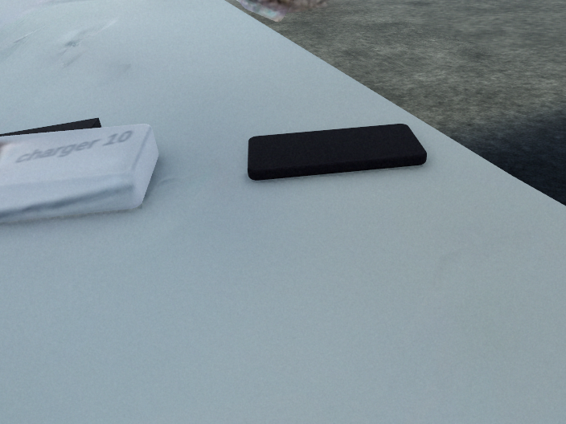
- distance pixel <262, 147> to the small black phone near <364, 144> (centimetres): 8.3
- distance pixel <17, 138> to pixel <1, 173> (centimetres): 6.2
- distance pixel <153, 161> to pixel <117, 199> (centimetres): 6.2
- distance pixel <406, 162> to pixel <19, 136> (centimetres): 30.7
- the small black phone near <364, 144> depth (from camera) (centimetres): 37.6
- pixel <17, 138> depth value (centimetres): 39.1
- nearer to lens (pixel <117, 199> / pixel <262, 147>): pixel <117, 199>
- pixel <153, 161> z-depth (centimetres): 38.5
